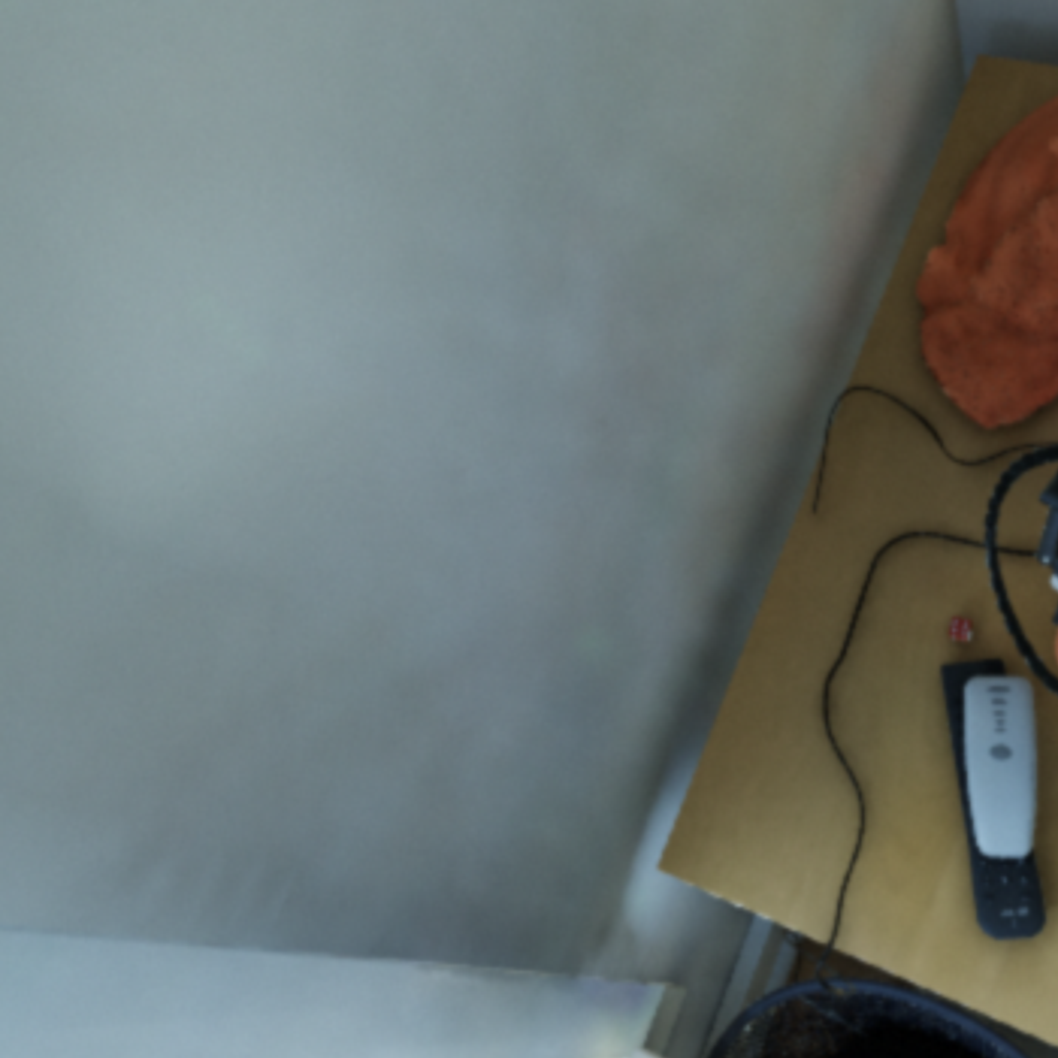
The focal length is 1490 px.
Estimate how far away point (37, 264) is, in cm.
50.4
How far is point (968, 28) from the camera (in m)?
1.45
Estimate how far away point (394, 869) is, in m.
0.89
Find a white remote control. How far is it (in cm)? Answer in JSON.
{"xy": [993, 705], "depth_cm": 113.8}
